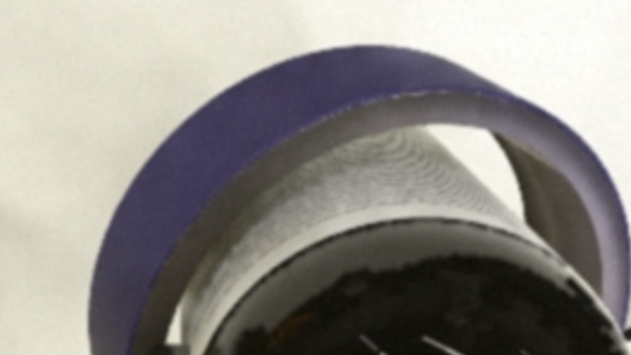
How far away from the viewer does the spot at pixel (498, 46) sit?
26.9 centimetres.
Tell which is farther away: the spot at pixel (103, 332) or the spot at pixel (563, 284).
The spot at pixel (103, 332).
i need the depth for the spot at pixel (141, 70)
25.9 centimetres.
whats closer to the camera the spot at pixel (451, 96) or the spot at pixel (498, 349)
The spot at pixel (498, 349).
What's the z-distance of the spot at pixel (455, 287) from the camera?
12.6 centimetres.
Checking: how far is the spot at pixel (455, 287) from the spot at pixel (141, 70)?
14.9 centimetres.
